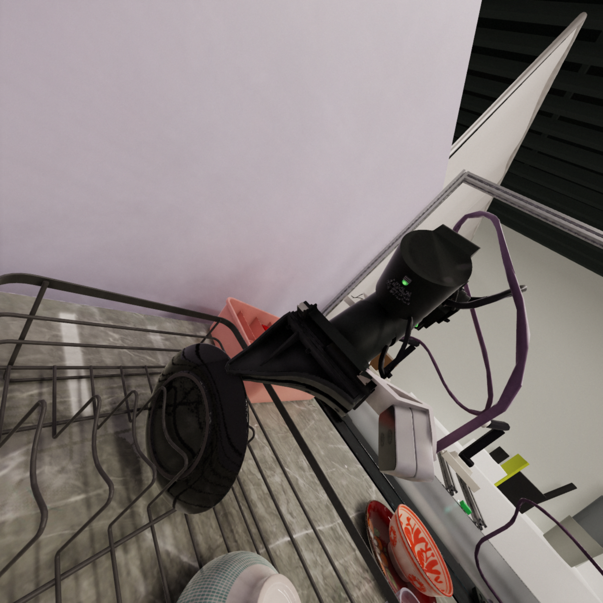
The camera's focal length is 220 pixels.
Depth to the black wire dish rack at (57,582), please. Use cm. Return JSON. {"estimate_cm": 14.3}
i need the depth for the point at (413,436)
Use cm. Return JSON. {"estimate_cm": 15.0}
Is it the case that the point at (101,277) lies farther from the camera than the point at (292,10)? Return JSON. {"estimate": true}
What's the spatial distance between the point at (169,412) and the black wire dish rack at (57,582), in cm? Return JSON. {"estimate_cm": 10.9}
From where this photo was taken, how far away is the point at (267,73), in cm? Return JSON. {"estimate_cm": 31.2}
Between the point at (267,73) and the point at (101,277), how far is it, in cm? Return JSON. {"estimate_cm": 40.8}
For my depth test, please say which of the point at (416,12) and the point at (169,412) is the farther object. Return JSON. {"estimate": "point at (416,12)"}
